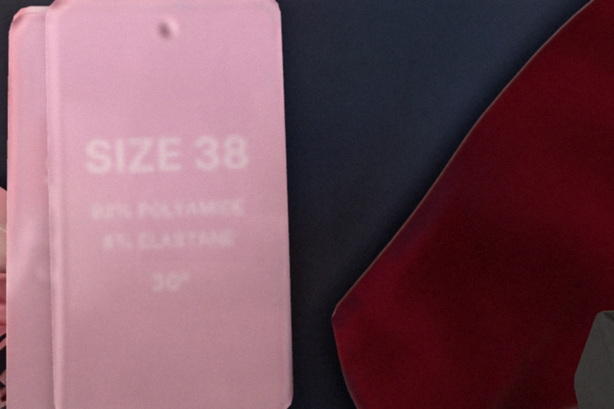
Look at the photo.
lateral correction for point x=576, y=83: right 7.4 cm
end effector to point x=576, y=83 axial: 8.5 cm
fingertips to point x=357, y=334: 7.1 cm
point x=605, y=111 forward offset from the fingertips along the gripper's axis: 8.0 cm
